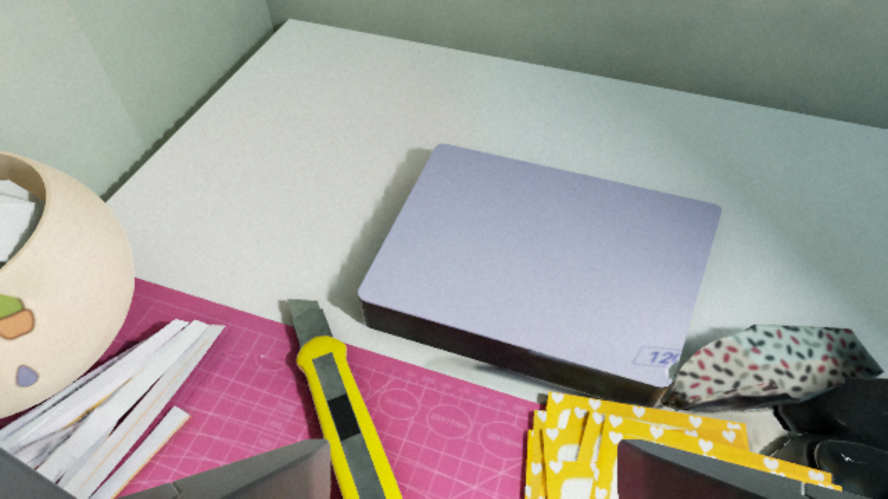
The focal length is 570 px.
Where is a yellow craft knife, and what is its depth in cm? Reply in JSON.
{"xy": [355, 451], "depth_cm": 26.7}
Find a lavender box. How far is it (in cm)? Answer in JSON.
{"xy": [602, 384], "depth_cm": 28.9}
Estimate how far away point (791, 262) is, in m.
0.358
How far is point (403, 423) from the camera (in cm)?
29.0
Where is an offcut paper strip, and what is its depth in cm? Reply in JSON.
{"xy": [40, 434], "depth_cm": 27.6}
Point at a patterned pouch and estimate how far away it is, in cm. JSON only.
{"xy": [766, 356], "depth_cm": 27.7}
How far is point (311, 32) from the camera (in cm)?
53.3
